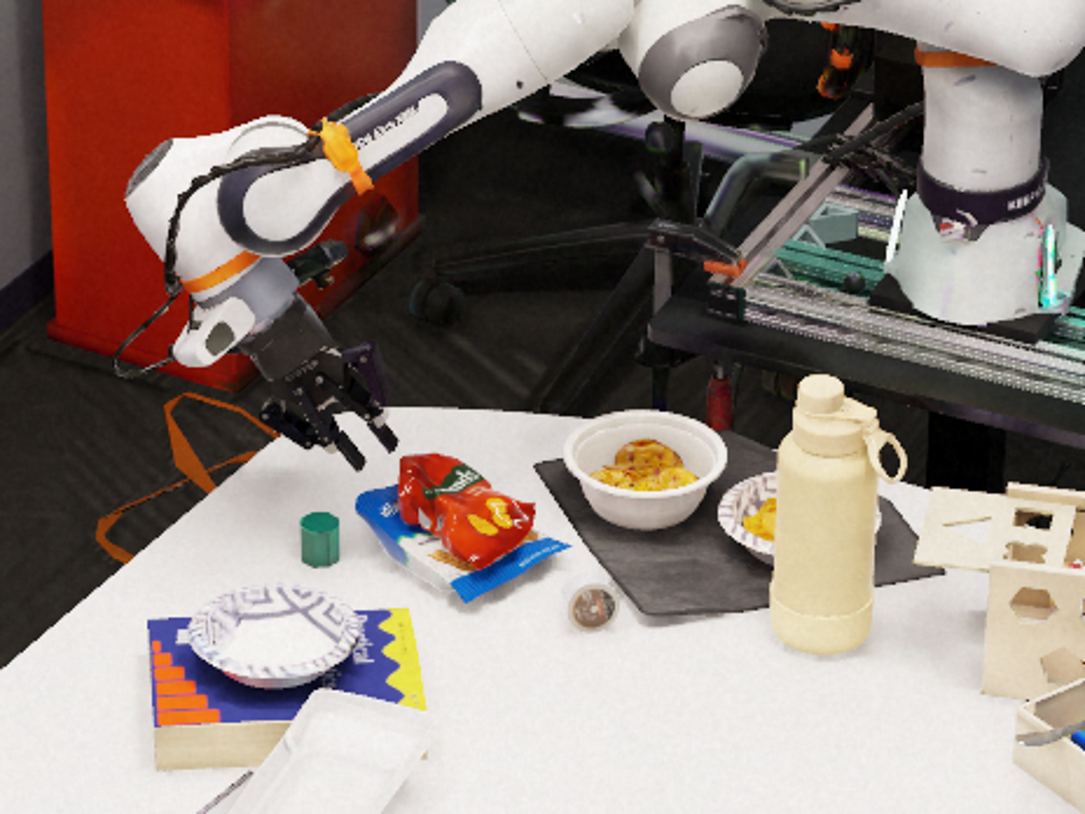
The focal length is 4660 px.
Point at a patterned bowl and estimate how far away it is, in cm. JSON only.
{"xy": [286, 653], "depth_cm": 417.8}
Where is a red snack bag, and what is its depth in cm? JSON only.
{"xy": [433, 501], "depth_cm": 436.5}
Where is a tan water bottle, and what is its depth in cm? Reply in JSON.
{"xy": [819, 487], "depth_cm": 416.0}
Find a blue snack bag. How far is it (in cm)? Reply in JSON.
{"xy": [417, 548], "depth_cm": 435.6}
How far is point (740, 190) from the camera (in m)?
4.807
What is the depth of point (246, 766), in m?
4.108
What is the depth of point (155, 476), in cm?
593.0
